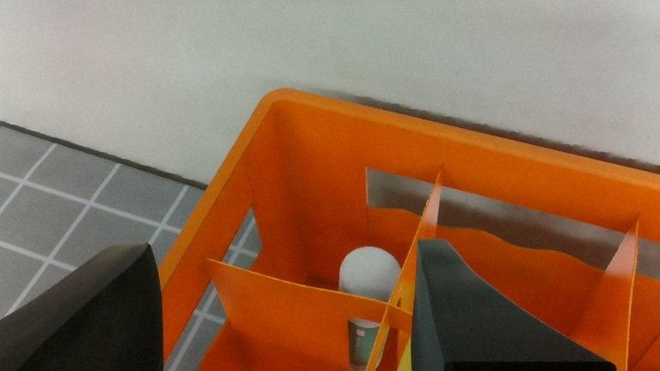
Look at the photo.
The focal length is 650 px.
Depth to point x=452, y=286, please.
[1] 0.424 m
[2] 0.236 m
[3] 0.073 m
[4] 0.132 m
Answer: [3] 0.073 m
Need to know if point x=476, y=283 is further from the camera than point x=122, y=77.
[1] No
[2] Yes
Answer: [1] No
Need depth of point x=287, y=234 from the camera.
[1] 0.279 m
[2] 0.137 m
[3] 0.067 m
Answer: [1] 0.279 m
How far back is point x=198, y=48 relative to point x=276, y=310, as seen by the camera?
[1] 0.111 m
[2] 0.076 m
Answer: [2] 0.076 m
